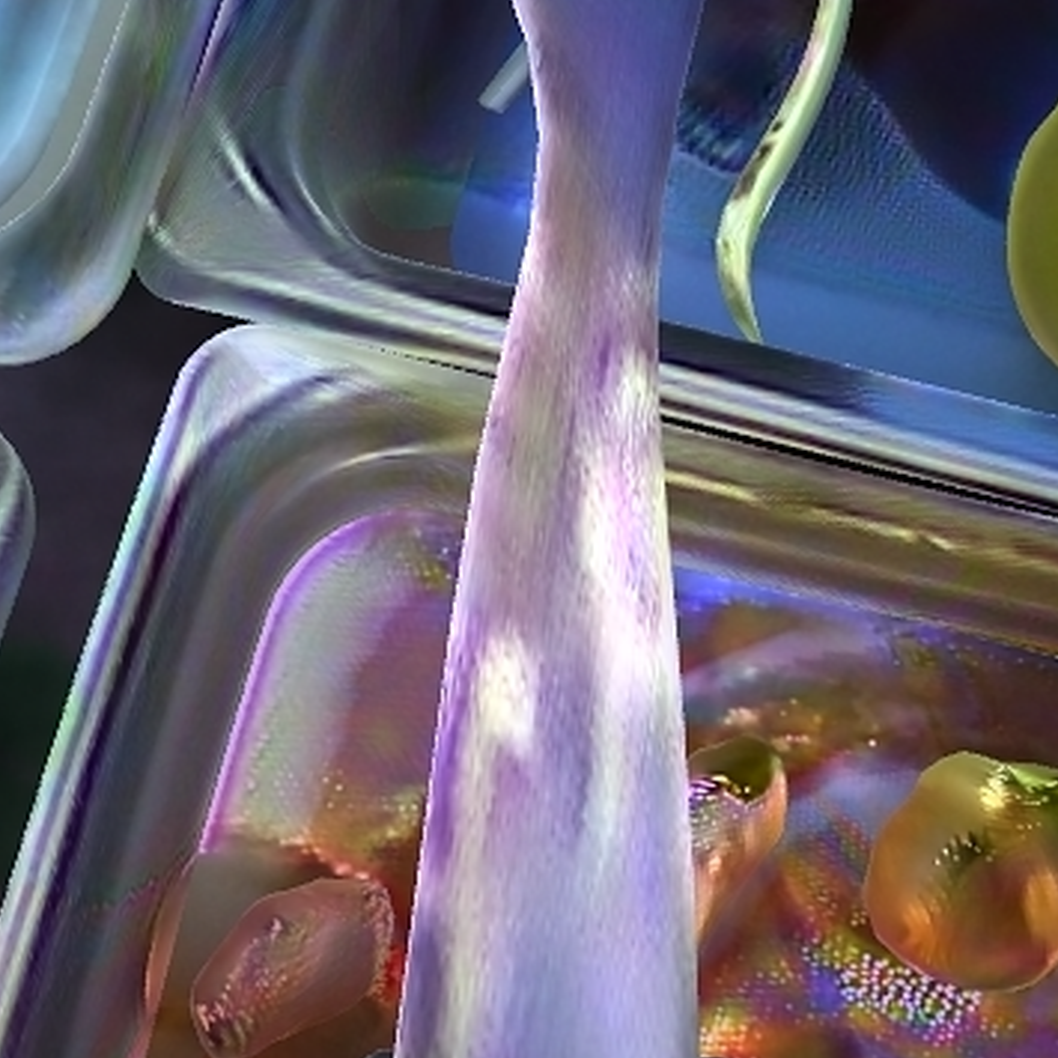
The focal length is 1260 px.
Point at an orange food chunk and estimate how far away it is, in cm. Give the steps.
Location: (1002, 874)
Endpoints: (963, 989), (1013, 763)
Span in the image = √((1013 - 963)² + (989 - 763)²) = 231 px
True span ≈ 4.2 cm
Depth = focal length · true span / span in the image = 1260 · 4.2 / 231 = 22.9 cm
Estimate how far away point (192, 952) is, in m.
0.224
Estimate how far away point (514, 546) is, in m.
0.113
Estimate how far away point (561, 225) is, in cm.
12.3
